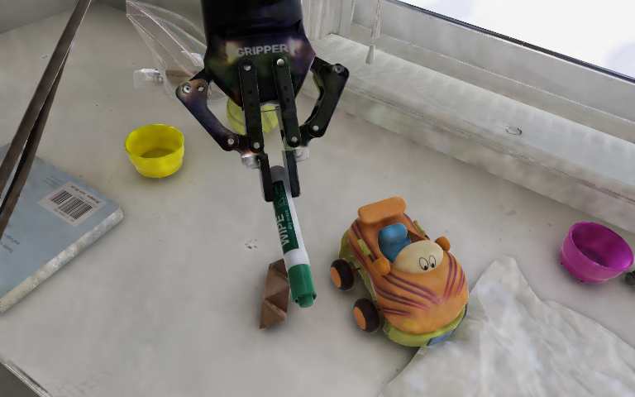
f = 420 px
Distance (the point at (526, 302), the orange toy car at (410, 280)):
14.0 centimeters
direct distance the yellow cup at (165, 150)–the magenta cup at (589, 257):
46.4 centimeters
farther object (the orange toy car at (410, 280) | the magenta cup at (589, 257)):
the magenta cup
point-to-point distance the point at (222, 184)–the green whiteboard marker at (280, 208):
15.2 centimeters
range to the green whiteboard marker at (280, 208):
32.4 centimeters
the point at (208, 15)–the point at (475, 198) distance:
34.0 centimeters
